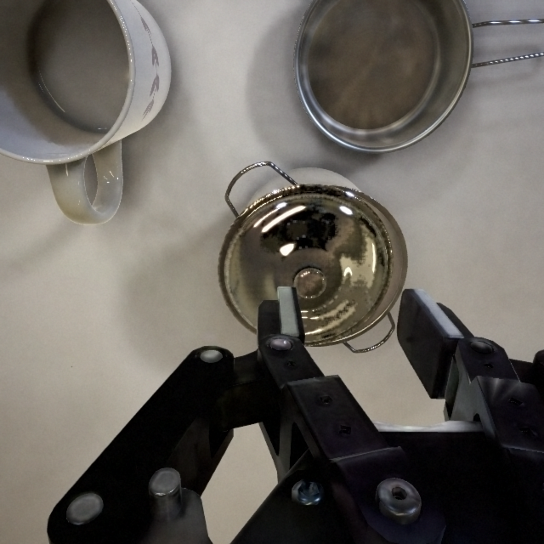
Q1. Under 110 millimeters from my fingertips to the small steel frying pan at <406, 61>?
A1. no

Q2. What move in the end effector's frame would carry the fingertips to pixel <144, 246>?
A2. 108 millimeters left, then 25 millimeters down, then 147 millimeters forward

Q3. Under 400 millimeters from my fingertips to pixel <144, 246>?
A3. yes

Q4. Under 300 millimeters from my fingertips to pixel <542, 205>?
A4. yes

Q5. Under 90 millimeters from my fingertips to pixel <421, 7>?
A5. no

